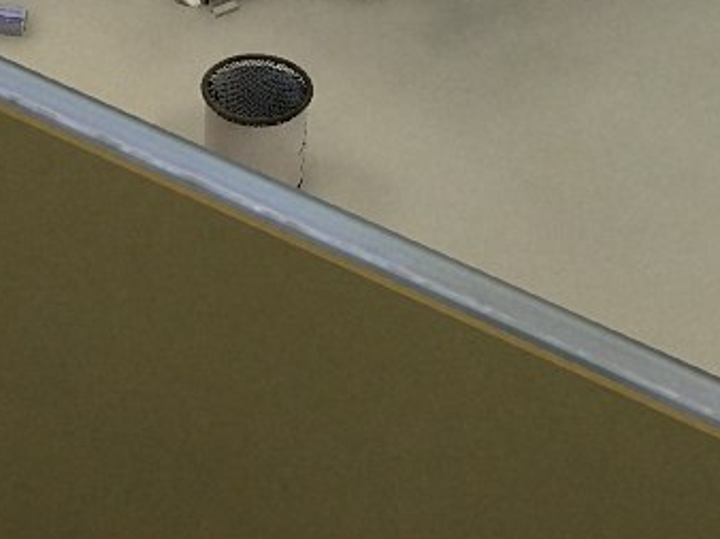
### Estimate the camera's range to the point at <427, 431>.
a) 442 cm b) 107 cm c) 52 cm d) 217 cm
d)

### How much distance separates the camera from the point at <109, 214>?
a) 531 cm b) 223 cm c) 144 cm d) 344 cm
b)

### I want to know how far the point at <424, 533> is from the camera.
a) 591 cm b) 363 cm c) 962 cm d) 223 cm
d)

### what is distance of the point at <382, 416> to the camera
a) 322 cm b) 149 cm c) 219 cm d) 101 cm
c)

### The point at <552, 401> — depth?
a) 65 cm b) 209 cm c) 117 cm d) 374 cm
b)

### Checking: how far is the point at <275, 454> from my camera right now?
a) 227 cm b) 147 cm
a)

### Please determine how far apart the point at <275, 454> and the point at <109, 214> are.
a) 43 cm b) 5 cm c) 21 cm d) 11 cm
c)

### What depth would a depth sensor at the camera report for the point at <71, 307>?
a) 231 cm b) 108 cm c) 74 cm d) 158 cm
a)

